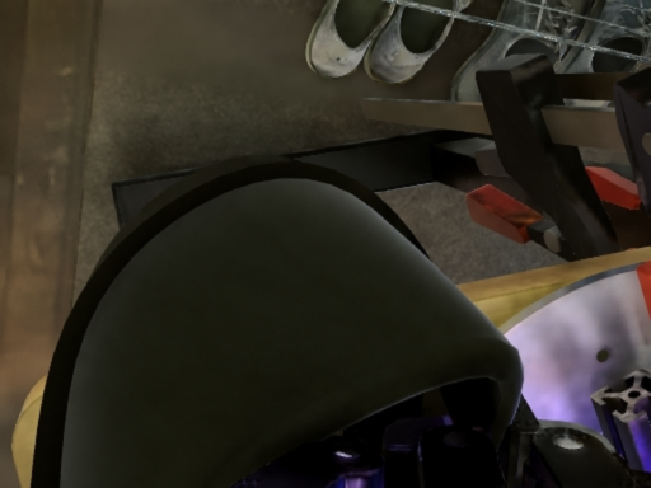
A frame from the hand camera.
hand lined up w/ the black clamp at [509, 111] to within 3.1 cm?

No

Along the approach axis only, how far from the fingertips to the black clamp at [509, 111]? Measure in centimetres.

18.5

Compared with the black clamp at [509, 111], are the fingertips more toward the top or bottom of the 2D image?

Bottom

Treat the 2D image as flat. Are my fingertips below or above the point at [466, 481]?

Above

